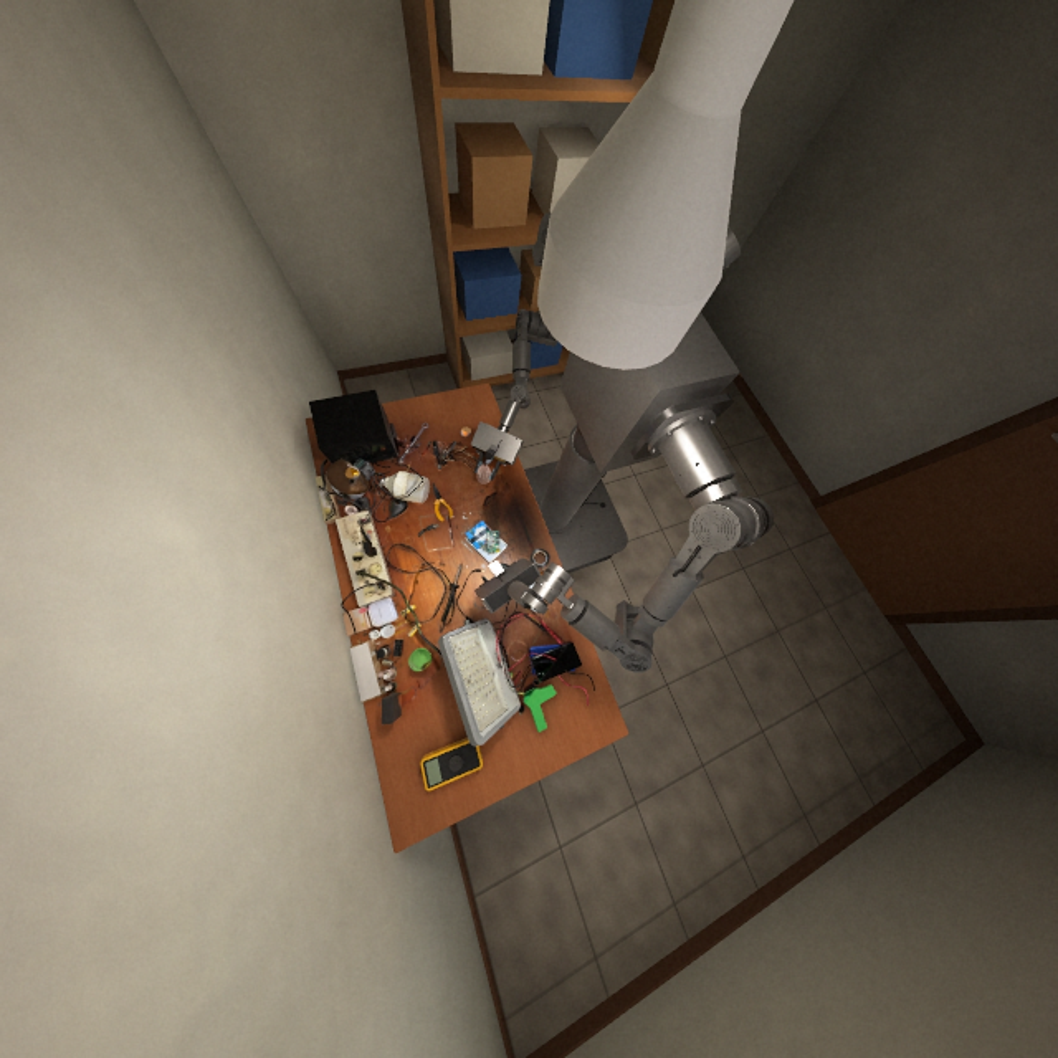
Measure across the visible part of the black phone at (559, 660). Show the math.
True size ≈ 14.7 cm
Endpoints: (534, 670), (578, 653)
Size in the image = √((578 - 534)² + (670 - 653)²) = 47 px
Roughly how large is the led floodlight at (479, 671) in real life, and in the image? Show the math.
True size ≈ 27.8 cm
Endpoints: (464, 623), (497, 728)
Size in the image = √((497 - 464)² + (728 - 623)²) = 110 px
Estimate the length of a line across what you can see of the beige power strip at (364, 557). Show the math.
True size ≈ 29.3 cm
Endpoints: (352, 514), (377, 601)
Size in the image = √((377 - 352)² + (601 - 514)²) = 91 px
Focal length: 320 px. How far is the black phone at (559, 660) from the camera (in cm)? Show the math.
Distance = focal length · true size / size in the image = 320 · 14.7 / 47 = 100.1 cm
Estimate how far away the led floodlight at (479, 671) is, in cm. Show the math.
Distance = focal length · true size / size in the image = 320 · 27.8 / 110 = 80.9 cm
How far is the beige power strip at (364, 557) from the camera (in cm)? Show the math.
Distance = focal length · true size / size in the image = 320 · 29.3 / 91 = 103.0 cm
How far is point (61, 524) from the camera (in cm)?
32.8
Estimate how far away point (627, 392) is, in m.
0.619
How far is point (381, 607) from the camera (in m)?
0.954
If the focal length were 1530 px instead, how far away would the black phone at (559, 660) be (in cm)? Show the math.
Distance = focal length · true size / size in the image = 1530 · 14.7 / 47 = 478.5 cm
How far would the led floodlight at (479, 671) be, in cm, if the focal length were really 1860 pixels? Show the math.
Distance = focal length · true size / size in the image = 1860 · 27.8 / 110 = 470.1 cm
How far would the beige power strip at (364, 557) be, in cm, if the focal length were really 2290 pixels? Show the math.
Distance = focal length · true size / size in the image = 2290 · 29.3 / 91 = 737.3 cm
